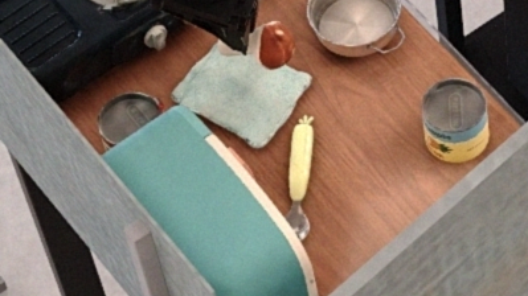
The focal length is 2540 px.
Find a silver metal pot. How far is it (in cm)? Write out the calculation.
Pixel: (339, 7)
Opposite edges: (307, 14), (400, 10)
Size in the image = sqrt((400 - 307)^2 + (14 - 10)^2) = 93 px
Actual size: about 9.8 cm
Depth = focal length * actual size / size in the image = 2540 * 9.8 / 93 = 267.7 cm
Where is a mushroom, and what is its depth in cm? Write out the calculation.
Pixel: (269, 37)
Opposite edges: (255, 29), (287, 62)
Size in the image = sqrt((287 - 255)^2 + (62 - 29)^2) = 46 px
Actual size: about 4.7 cm
Depth = focal length * actual size / size in the image = 2540 * 4.7 / 46 = 259.5 cm
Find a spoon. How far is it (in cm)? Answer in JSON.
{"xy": [303, 226], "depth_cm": 254.9}
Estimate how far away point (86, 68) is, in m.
2.642
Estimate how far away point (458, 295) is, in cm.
244.8
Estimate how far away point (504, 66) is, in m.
3.306
